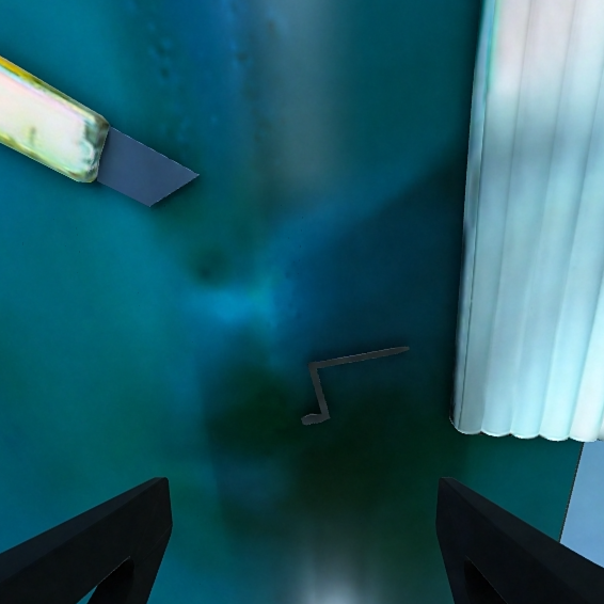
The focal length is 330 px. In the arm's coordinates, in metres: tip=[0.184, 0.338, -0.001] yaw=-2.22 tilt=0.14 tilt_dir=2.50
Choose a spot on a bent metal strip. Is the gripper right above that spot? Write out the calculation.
Bent metal strip: at (320, 396)
Where the gripper would land: (313, 358)
Error right in the picture ≈ 0.003 m
Error up in the picture ≈ -0.017 m
Picture right, in the arm's axes = (cos(yaw), sin(yaw)) = (cos(-2.22), sin(-2.22)) = (-0.605, -0.797)
Picture up, in the arm's axes = (-sin(yaw), cos(yaw)) = (0.797, -0.605)
Move = error right · picture right + error up · picture up = 0.003 · (-0.605, -0.797) + (-0.017) · (0.797, -0.605) = (-0.015, 0.008) m
New position = tip + move = (0.184, 0.338) + (-0.015, 0.008) = (0.169, 0.346) m
Length of the move = √((-0.015)² + 0.008²) = 0.017 m
Lined up (within 0.02 m)? 0.017 < 0.02, so yes
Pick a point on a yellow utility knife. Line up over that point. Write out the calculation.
Yellow utility knife: at (47, 114)
Where the gripper would land: (313, 358)
Error right in the picture ≈ -0.083 m
Error up in the picture ≈ 0.090 m
Picture right, in the arm's axes = (cos(yaw), sin(yaw)) = (cos(-2.22), sin(-2.22)) = (-0.605, -0.797)
Picture up, in the arm's axes = (-sin(yaw), cos(yaw)) = (0.797, -0.605)
Move = error right · picture right + error up · picture up = -0.083 · (-0.605, -0.797) + 0.090 · (0.797, -0.605) = (0.122, 0.012) m
New position = tip + move = (0.184, 0.338) + (0.122, 0.012) = (0.306, 0.350) m
Length of the move = √(0.122² + 0.012²) = 0.123 m
Lined up before moving (within 0.02 m)? 0.123 ≥ 0.02, so no
